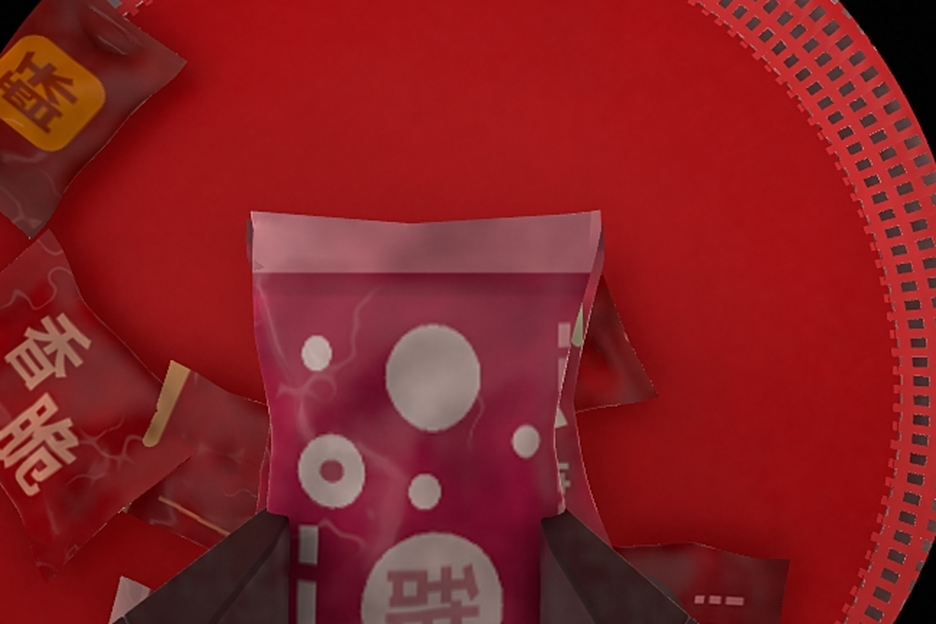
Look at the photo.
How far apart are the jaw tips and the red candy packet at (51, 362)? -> 3.9 inches, roughly.
